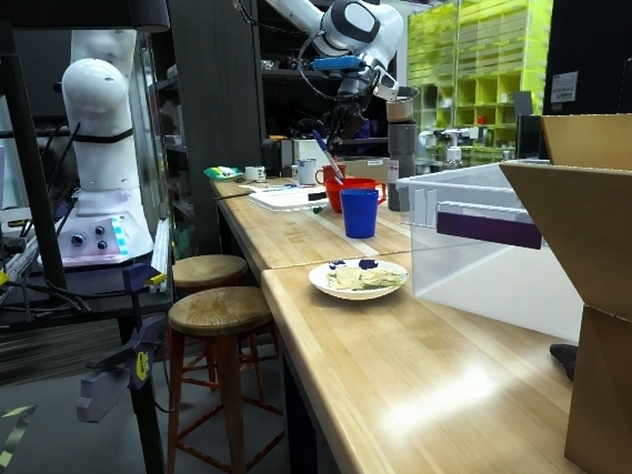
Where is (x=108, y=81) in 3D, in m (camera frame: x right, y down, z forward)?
(-0.369, -0.276, 0.821)

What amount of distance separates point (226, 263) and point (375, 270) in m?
1.241

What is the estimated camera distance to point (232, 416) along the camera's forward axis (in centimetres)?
125.8

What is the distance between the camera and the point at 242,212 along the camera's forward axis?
124.2cm

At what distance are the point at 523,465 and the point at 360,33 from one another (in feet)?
2.948

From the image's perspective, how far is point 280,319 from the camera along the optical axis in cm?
58.0

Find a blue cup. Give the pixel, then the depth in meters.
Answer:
(357, 218), 0.894 meters

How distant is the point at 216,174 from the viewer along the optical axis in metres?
1.966

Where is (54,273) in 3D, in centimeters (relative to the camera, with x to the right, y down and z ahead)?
(-42.7, 6.1, 75.2)

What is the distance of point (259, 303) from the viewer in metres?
1.371

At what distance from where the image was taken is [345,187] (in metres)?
1.121

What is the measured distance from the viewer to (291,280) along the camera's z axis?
2.260 feet

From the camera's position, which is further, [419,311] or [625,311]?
[419,311]

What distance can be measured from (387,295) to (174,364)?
38.31 inches

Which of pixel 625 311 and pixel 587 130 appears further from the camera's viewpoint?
pixel 587 130

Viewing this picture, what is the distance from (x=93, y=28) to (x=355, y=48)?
0.679 m

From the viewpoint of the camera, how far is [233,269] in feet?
5.678

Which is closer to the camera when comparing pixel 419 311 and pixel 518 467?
pixel 518 467

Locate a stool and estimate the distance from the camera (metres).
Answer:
(189,316), 1.297 metres
